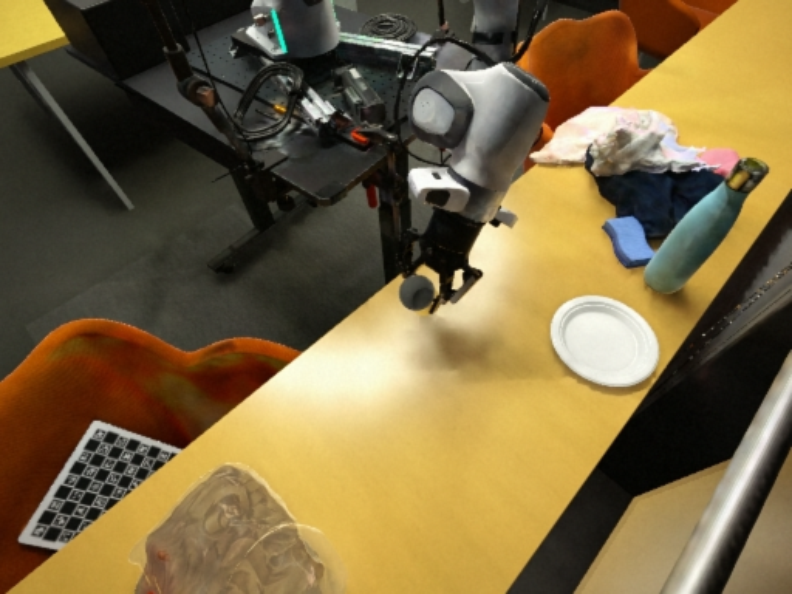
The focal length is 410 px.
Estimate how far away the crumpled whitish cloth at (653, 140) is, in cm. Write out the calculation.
Real size ≈ 12.6 cm
Endpoints: (653, 111), (655, 173)
Apparent size = √((655 − 653)² + (173 − 111)²) = 62 px
Depth = focal length × real size ÷ apparent size = 410 × 12.6 ÷ 62 = 83.3 cm
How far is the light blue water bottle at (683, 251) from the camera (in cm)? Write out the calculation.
Real size ≈ 22.0 cm
Endpoints: (651, 289), (736, 190)
Apparent size = √((736 − 651)² + (289 − 190)²) = 130 px
Depth = focal length × real size ÷ apparent size = 410 × 22.0 ÷ 130 = 69.4 cm
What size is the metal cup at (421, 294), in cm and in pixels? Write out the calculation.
Real size ≈ 6.0 cm
Endpoints: (400, 284), (434, 301)
Apparent size = √((434 − 400)² + (301 − 284)²) = 38 px
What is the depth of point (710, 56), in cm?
124.6
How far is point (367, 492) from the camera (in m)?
0.593
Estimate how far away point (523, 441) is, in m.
0.625
